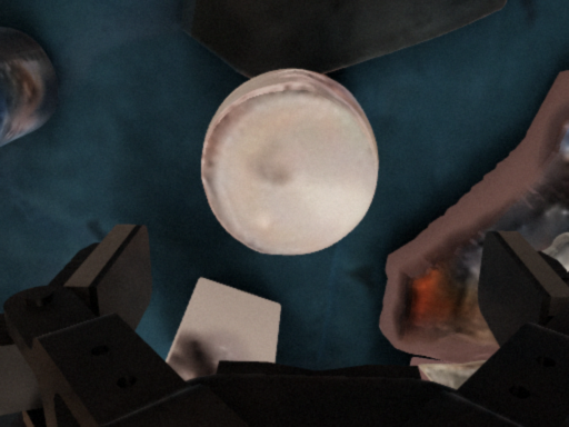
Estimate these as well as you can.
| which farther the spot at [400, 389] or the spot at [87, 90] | the spot at [87, 90] |
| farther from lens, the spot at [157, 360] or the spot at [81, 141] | the spot at [81, 141] |
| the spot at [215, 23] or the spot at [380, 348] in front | the spot at [215, 23] |
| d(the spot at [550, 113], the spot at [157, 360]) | 10 inches |
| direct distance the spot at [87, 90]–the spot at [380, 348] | 8 inches |
